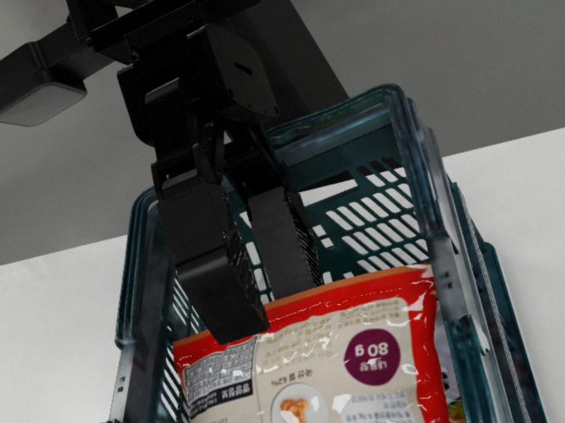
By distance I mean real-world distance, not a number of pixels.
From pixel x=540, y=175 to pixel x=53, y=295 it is 50.5 centimetres.
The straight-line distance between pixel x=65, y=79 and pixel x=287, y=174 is 14.3 centimetres.
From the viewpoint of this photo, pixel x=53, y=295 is 81.3 centimetres away.
